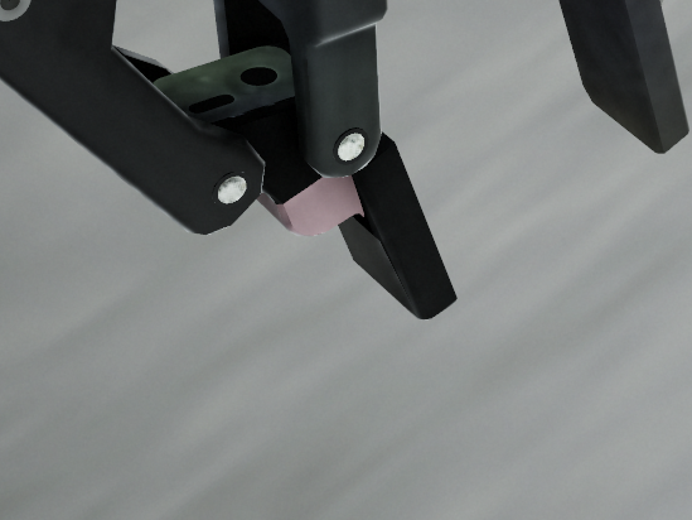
the spot at pixel (299, 39) depth from viewpoint = 11.5 in
the spot at pixel (19, 25) z distance from camera = 10.4 in
depth reading for the spot at pixel (252, 8) = 12.3 in
the spot at pixel (637, 110) depth estimate = 13.6 in
line length the spot at pixel (637, 110) to the spot at pixel (352, 73) = 2.6 in
the spot at pixel (340, 205)–the spot at pixel (339, 71) distance = 1.1 in
